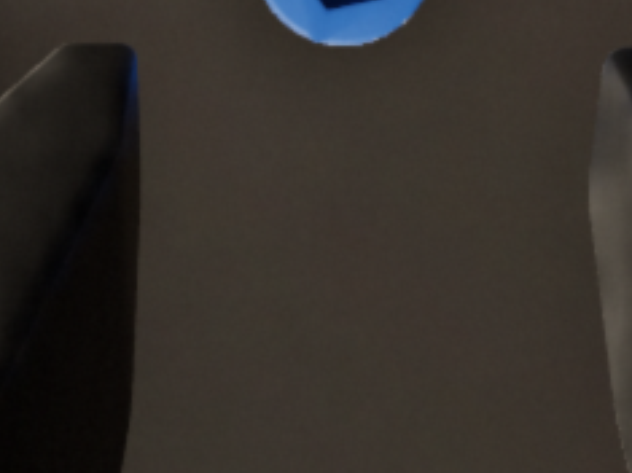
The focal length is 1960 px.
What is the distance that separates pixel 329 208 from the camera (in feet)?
0.558

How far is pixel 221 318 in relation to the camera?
0.565ft

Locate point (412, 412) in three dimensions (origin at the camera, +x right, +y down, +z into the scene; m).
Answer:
(0.009, 0.016, 0.175)

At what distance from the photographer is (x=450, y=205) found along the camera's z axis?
0.559ft

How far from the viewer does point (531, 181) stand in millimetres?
170

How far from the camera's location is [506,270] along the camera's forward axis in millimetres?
172

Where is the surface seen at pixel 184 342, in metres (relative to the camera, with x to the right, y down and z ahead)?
(-0.012, 0.009, 0.173)

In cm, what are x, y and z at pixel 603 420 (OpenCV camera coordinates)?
(2.6, 1.6, 17.6)

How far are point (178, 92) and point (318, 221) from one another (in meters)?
0.017

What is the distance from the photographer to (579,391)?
0.576ft

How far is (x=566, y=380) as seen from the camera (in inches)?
6.89

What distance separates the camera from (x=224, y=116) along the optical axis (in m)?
0.167

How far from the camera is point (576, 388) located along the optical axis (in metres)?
0.175
